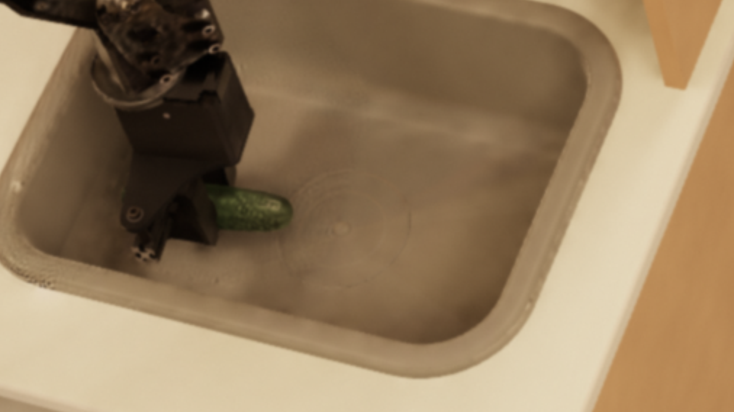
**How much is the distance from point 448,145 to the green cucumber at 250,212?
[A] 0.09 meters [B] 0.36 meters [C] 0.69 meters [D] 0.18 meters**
[A] 0.09 meters

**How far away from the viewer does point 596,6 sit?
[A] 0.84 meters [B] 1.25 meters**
[B] 1.25 meters

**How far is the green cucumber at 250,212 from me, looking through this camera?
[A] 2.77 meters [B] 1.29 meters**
[B] 1.29 meters

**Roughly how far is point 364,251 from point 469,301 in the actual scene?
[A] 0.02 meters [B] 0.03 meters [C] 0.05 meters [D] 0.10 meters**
[C] 0.05 meters

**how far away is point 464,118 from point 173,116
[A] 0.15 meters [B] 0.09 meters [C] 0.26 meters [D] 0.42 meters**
[A] 0.15 meters

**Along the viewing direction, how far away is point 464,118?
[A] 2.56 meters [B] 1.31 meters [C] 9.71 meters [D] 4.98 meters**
[B] 1.31 meters

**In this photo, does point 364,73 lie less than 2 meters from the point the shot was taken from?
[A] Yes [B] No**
[A] Yes

